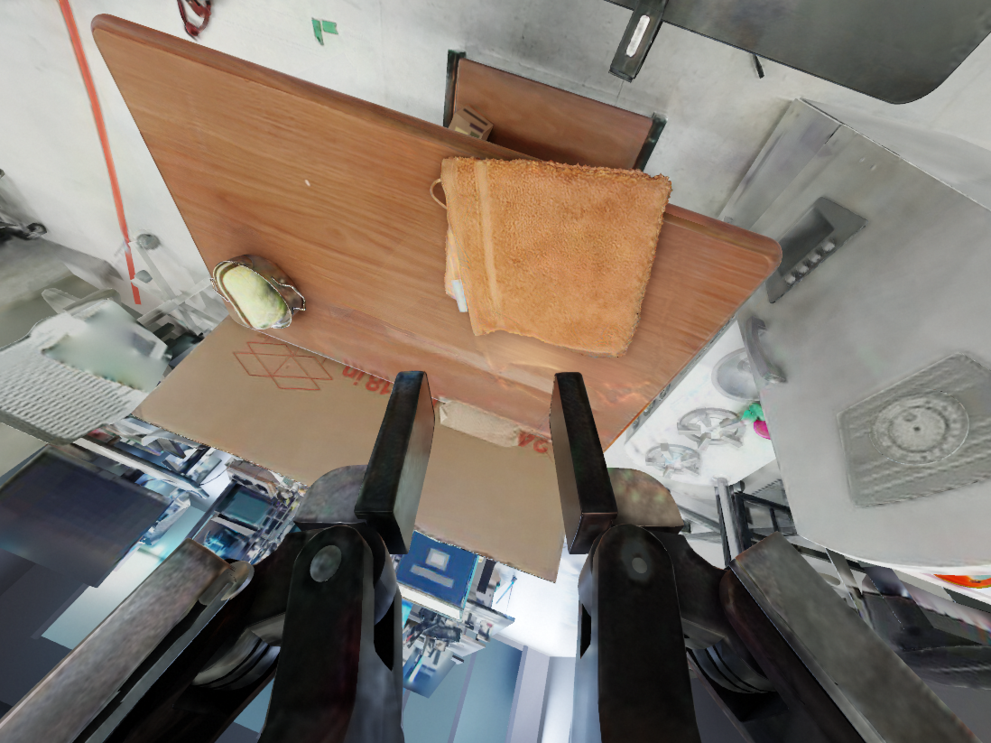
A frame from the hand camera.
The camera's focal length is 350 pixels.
<question>Now find how far the metal bowl @ (x=290, y=299) is from the orange folded towel @ (x=532, y=271).</question>
<answer>31.0 cm</answer>
<question>the orange folded towel, width</question>
<answer>17.9 cm</answer>
<question>Which one's nearer, the orange folded towel or the metal bowl?</question>
<answer>the orange folded towel</answer>
